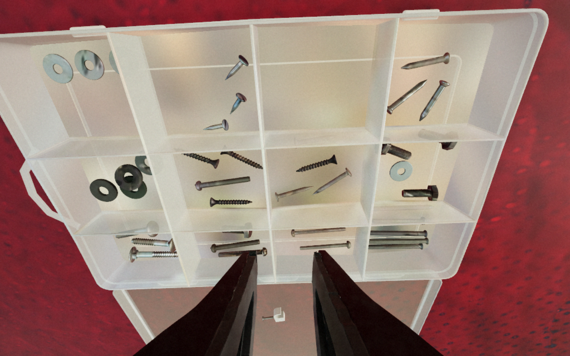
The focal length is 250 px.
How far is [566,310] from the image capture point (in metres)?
0.227

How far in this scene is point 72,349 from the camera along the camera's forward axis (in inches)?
9.87

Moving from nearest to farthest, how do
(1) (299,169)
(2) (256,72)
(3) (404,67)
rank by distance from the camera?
(2) (256,72) → (3) (404,67) → (1) (299,169)

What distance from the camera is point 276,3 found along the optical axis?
4.72 inches

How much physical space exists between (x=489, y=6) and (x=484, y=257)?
173 millimetres

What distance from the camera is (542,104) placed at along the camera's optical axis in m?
0.142

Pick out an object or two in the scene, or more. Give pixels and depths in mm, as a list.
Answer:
- dark washer (141, 192): 162 mm
- black washer (97, 182): 158 mm
- silver carriage bolt (158, 243): 177 mm

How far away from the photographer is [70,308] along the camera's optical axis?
0.730ft

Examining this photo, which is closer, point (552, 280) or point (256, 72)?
point (256, 72)

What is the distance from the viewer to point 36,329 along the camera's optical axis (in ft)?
0.773

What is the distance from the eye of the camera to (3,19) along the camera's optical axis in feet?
0.401

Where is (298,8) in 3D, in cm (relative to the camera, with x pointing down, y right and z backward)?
(-8.2, 0.6, -12.1)

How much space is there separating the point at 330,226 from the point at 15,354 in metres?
0.351

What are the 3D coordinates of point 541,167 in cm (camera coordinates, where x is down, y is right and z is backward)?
(-0.7, 16.4, -16.1)

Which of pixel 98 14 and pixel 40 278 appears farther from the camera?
pixel 40 278

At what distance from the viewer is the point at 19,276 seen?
0.204 metres

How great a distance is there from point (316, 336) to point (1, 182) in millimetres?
216

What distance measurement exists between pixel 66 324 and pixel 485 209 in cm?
36.4
